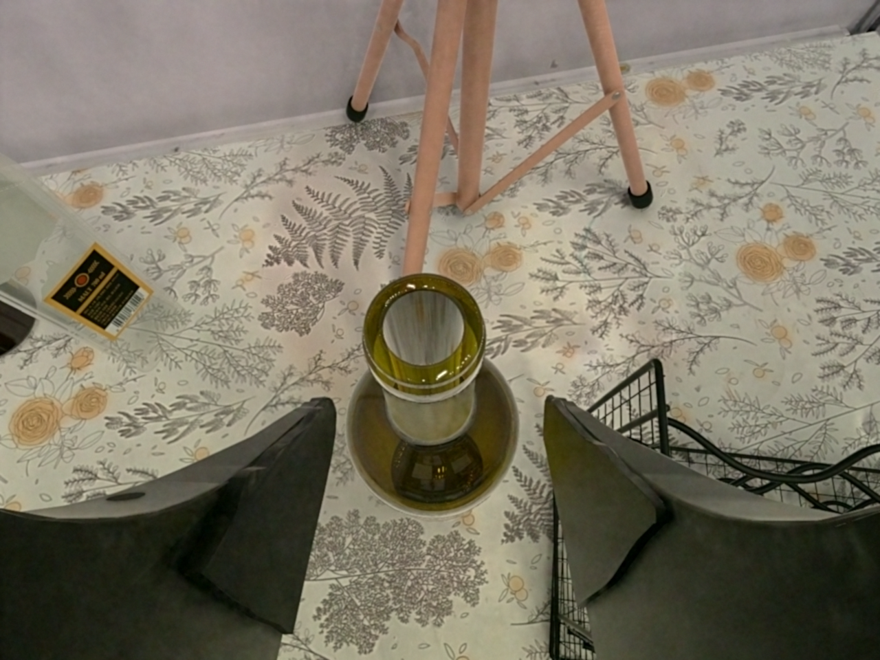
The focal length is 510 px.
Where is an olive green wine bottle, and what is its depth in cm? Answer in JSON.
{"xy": [437, 422], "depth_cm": 14.8}
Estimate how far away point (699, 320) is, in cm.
43.0
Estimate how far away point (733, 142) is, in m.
0.498
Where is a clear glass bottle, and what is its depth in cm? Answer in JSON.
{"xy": [113, 298], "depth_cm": 34.1}
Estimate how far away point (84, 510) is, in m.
0.061
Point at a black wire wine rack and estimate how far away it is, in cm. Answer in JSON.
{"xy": [766, 475], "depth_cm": 19.6}
